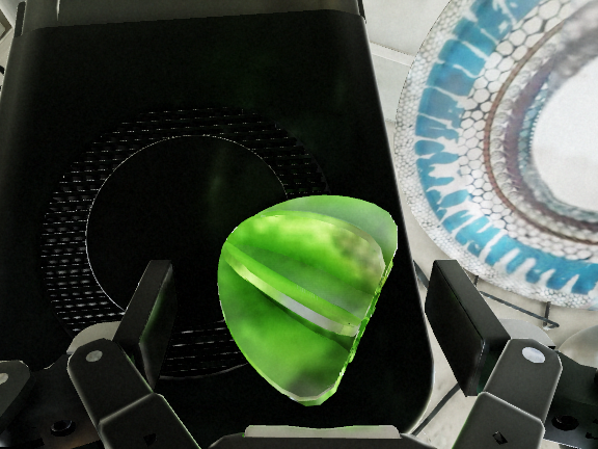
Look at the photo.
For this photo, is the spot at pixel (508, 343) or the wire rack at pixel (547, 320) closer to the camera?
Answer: The spot at pixel (508, 343) is closer to the camera.
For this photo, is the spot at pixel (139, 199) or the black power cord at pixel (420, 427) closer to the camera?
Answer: The spot at pixel (139, 199) is closer to the camera.
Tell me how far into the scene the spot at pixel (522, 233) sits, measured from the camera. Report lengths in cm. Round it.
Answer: 46 cm from the camera.
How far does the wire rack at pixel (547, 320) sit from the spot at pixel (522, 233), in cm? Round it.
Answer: About 10 cm apart.
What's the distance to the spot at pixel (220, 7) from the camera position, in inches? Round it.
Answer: Around 8 in.
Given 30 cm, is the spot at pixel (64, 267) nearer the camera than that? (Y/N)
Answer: Y.
